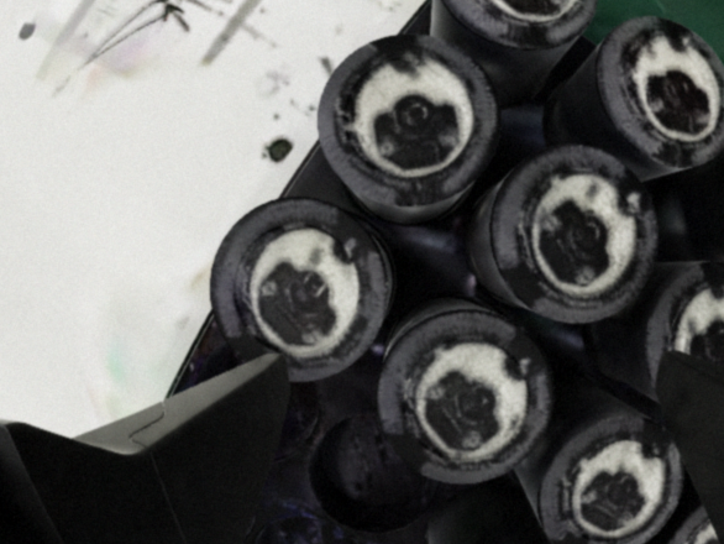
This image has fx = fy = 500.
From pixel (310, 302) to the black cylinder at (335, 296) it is 0.9 cm.
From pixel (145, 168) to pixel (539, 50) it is 21.9 cm.
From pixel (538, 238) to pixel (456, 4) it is 8.8 cm.
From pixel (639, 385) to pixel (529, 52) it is 13.3 cm.
